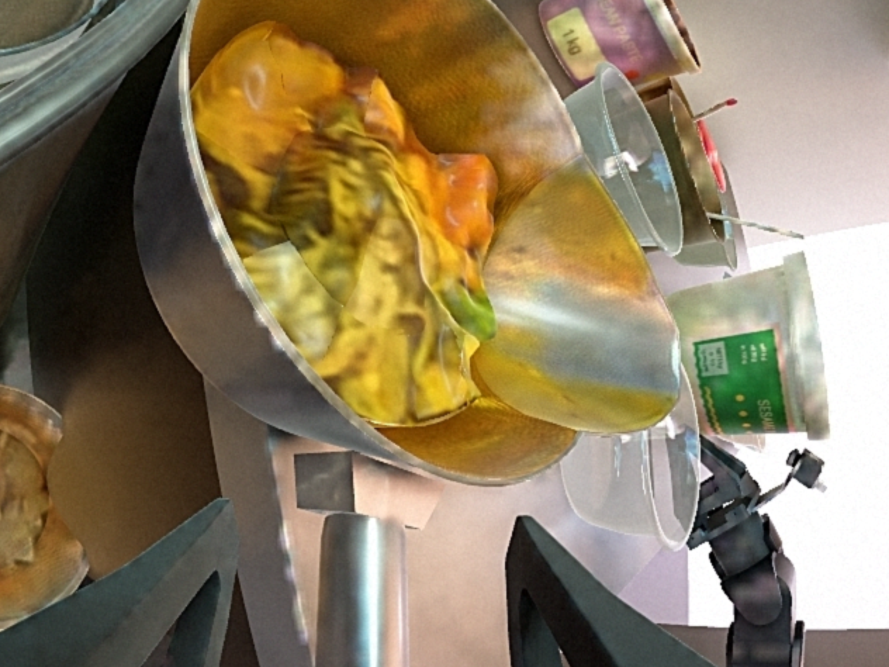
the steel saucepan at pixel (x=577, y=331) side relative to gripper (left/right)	Right
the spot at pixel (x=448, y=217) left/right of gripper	Right
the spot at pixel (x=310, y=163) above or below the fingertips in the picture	Above
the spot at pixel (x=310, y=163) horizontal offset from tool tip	Left: 3.0 centimeters
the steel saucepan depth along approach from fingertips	18.5 centimeters
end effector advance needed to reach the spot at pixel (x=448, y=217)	19.3 centimeters
